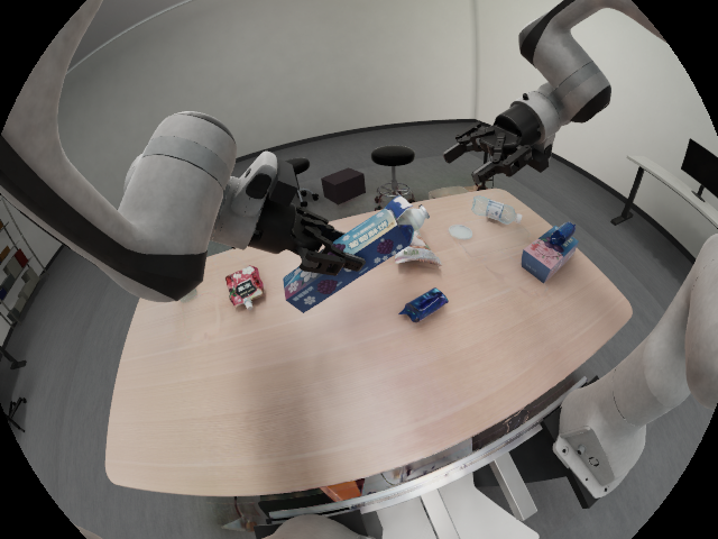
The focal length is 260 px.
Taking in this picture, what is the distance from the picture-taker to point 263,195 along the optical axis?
28.0 centimetres

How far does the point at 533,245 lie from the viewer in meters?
0.585

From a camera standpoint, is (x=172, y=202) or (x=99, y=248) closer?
(x=99, y=248)

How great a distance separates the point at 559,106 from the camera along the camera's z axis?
29.0cm

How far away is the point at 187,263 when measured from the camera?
0.177m

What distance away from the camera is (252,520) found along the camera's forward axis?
2.188ft

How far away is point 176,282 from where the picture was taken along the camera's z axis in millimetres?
169

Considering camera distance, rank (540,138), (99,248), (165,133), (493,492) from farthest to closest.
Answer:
(493,492) > (540,138) > (165,133) > (99,248)

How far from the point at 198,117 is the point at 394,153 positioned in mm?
1748

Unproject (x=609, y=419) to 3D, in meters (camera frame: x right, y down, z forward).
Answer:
(0.349, 0.208, 0.203)

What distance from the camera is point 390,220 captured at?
388 mm

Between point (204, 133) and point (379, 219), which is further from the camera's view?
point (379, 219)

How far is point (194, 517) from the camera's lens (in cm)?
63.1

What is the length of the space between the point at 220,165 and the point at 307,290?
24.7 cm

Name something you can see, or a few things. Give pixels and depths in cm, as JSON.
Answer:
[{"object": "blue pack", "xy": [417, 304], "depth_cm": 50.6}, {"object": "stool", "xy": [395, 153], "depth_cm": 173.0}, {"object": "blue box", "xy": [378, 229], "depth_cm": 39.3}, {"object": "clear bottle", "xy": [478, 202], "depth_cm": 74.4}, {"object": "red jelly drink pouch", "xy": [248, 282], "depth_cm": 61.6}]

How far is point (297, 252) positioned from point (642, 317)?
2.205m

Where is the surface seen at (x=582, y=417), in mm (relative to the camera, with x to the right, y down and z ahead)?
(342, 226, 254)
